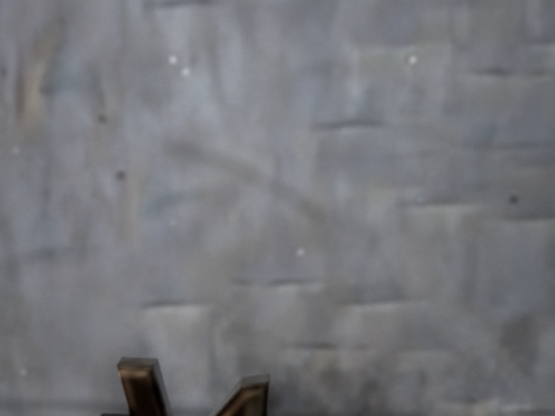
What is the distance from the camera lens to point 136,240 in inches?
7.00

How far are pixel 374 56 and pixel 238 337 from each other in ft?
0.269

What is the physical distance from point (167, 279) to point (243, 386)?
45mm

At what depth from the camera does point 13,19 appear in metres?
0.170

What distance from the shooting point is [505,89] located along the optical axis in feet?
0.570

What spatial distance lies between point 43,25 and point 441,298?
4.92 inches

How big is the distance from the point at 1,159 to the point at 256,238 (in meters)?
0.069

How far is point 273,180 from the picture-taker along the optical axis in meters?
0.176

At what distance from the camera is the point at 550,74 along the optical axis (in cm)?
17.3

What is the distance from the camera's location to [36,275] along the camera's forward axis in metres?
0.178

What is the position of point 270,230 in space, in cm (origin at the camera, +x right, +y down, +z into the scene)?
(-0.2, 0.6, 17.8)

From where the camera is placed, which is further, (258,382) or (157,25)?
(157,25)

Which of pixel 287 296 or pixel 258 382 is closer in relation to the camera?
pixel 258 382

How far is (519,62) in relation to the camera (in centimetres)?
17.3

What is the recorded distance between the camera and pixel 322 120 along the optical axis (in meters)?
0.174

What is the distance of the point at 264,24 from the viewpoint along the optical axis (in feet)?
0.560

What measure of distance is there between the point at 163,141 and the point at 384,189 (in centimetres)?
5.9

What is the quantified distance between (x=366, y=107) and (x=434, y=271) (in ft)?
0.154

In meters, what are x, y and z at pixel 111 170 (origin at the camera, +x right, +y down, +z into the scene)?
(-0.043, -0.010, 0.175)

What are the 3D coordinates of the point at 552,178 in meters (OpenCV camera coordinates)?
(0.072, -0.008, 0.176)
